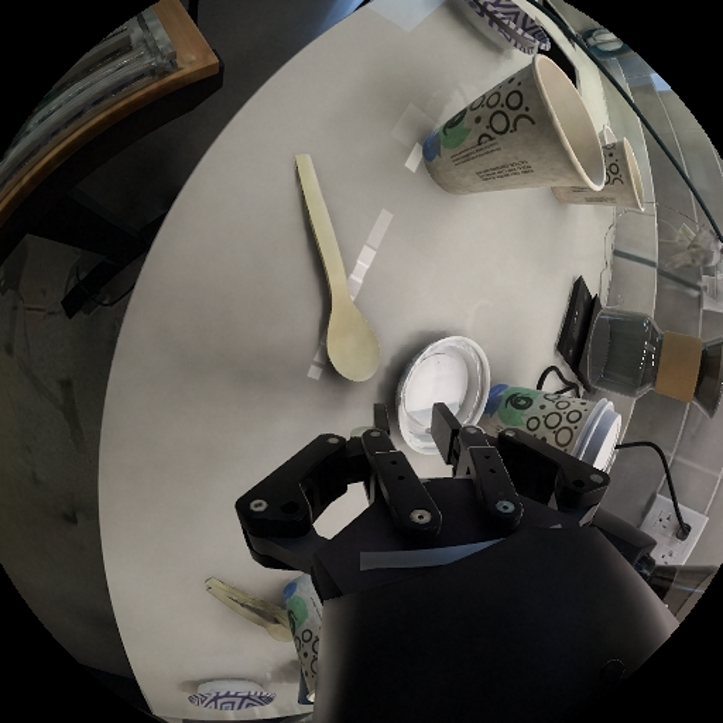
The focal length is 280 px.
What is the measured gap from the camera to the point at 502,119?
10.0cm

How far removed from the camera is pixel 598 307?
0.313 m

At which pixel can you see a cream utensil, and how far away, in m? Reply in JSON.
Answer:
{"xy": [349, 348], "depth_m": 0.179}

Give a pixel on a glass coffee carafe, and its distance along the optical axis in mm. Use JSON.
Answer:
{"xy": [614, 356], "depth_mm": 274}

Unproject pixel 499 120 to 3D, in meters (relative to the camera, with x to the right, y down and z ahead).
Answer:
(0.074, -0.130, 0.102)

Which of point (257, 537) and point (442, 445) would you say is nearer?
point (257, 537)

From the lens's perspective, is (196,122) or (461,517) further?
(196,122)

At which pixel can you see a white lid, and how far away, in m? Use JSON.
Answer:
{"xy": [603, 432], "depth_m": 0.143}

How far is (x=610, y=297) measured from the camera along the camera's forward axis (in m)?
0.387

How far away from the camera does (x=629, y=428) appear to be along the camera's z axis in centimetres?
31.3

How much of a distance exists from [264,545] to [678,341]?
465mm

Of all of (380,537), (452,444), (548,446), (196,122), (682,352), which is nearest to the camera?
(380,537)

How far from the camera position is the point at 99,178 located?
0.561 m

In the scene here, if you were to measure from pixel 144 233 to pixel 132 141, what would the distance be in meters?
0.532

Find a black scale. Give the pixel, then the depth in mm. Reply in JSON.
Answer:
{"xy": [578, 353], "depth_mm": 317}

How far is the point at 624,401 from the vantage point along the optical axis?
1.063 feet

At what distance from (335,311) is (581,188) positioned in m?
0.323

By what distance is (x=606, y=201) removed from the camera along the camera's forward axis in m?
0.202

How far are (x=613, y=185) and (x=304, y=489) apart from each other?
1.249 feet

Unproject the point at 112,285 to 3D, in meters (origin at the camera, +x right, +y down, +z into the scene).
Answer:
(-0.869, -0.264, 0.700)

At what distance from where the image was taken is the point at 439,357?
214mm
